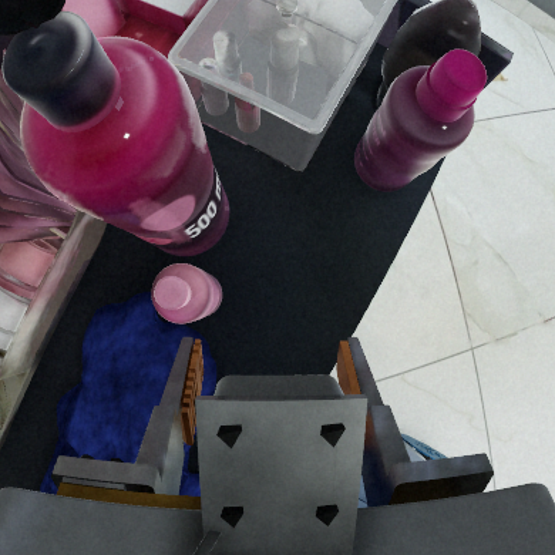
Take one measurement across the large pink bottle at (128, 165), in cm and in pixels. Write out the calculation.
True size ≈ 5.5 cm
Edge pixels: (78, 209), (196, 107)
Apparent size = √((196 − 78)² + (209 − 107)²) = 156 px
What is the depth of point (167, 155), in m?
0.14
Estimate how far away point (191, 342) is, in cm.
15.8
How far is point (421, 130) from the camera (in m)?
0.22
